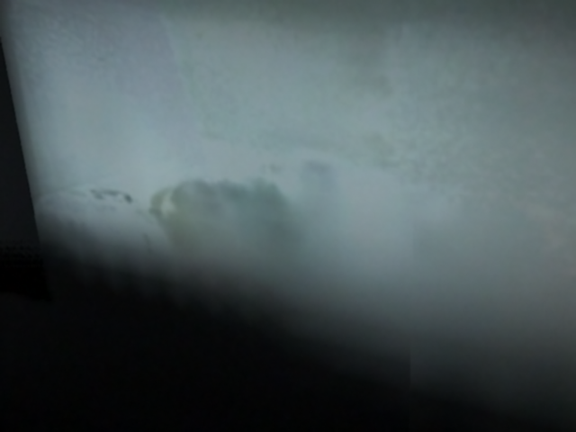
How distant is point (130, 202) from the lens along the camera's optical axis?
1.054 meters

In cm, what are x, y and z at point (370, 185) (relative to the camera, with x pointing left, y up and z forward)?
(-9.4, 3.4, 87.9)

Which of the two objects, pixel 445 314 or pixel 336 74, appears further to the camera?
pixel 445 314

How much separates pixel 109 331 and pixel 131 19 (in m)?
0.486

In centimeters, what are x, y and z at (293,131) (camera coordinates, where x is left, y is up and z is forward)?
(-0.7, 9.8, 89.6)

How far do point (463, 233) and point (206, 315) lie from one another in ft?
1.303

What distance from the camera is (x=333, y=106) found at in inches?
33.90

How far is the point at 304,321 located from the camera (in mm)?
998

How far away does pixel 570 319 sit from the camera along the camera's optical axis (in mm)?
832

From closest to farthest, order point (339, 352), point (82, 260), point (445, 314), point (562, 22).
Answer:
point (562, 22) → point (445, 314) → point (339, 352) → point (82, 260)

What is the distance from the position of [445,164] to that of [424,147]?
29 millimetres

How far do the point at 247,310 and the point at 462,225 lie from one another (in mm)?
329

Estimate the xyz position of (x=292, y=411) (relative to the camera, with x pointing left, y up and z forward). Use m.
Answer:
(-0.007, -0.271, 1.069)

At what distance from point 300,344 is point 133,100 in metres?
0.383

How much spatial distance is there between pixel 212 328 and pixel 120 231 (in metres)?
0.188

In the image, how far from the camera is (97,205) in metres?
1.085

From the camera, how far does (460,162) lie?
2.688ft

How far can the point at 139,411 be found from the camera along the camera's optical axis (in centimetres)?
121.8

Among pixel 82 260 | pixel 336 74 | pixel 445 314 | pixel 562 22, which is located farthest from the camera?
pixel 82 260

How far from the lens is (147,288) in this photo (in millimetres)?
1104

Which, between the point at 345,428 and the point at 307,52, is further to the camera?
the point at 345,428

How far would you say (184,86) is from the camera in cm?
94.1

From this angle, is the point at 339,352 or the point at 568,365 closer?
the point at 568,365
